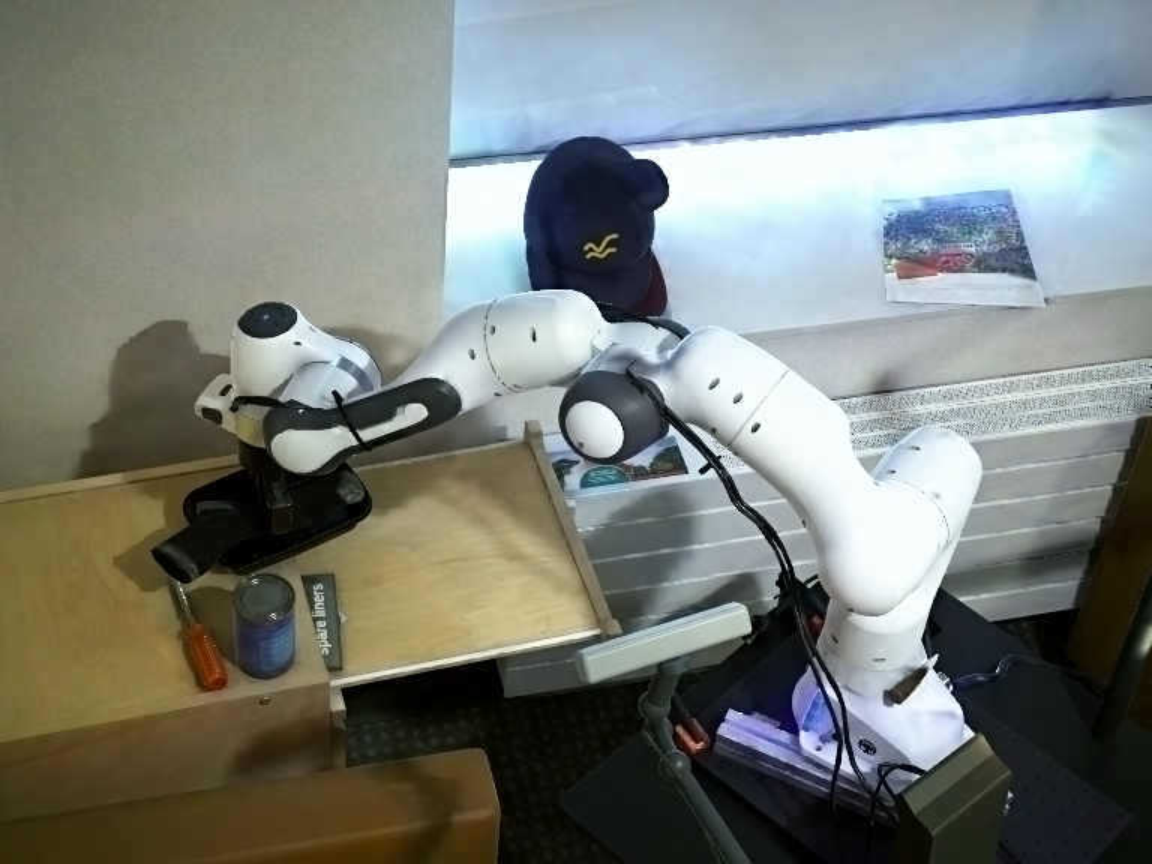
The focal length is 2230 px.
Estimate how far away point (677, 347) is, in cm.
240.3
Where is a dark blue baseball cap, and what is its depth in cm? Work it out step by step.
Location: (611, 239)
Edges: (525, 204), (653, 233)
Span in pixels = √((653 − 525)² + (233 − 204)²) = 131 px
True span ≈ 18.5 cm
Distance = focal length × true span / span in pixels = 2230 × 18.5 / 131 = 314.9 cm
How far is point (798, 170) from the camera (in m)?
3.39
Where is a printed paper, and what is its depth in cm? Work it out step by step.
Location: (947, 261)
Edges: (883, 253), (1027, 248)
Span in pixels = √((1027 − 883)² + (253 − 248)²) = 144 px
True span ≈ 21.8 cm
Distance = focal length × true span / span in pixels = 2230 × 21.8 / 144 = 337.6 cm
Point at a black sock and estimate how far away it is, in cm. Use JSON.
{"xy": [212, 533], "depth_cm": 274.4}
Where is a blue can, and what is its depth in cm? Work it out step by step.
Location: (269, 654)
Edges: (234, 643), (295, 642)
Span in pixels = √((295 − 234)² + (643 − 642)²) = 61 px
True span ≈ 7.3 cm
Distance = focal length × true span / span in pixels = 2230 × 7.3 / 61 = 266.9 cm
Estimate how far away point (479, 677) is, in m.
3.57
